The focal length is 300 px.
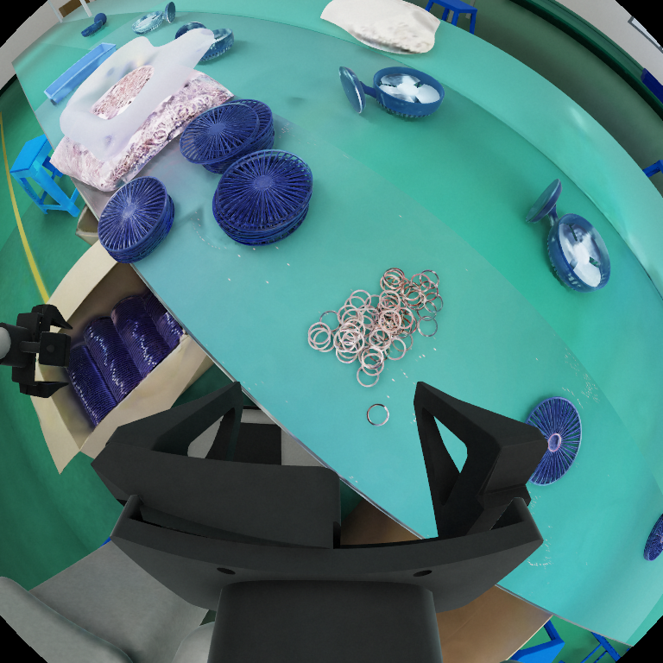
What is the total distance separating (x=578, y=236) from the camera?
39.8 cm

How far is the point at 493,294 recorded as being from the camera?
0.418m

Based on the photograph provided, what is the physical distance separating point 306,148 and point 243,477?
21.18 inches

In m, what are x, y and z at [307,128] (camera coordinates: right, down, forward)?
(-0.044, -0.381, 0.473)

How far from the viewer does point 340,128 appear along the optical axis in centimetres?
47.3

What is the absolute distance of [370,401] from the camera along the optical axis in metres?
0.391

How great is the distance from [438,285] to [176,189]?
0.477 meters

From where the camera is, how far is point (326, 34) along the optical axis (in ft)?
1.800

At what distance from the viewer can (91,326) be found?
33.74 inches

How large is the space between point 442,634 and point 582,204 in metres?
1.323

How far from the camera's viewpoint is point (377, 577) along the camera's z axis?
0.147 feet

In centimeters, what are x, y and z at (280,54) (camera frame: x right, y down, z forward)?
(-12.9, -70.6, 52.9)

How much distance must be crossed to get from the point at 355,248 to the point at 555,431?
42.9cm

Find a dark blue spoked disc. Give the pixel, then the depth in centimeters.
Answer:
(134, 207), 39.1 centimeters

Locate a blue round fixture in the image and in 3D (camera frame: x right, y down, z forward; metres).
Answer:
(564,251), at (0.395, -0.135, 0.391)

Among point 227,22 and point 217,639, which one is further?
point 227,22

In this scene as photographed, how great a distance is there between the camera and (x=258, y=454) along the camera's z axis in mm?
862

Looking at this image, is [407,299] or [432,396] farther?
[407,299]

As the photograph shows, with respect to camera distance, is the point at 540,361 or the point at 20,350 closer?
the point at 20,350
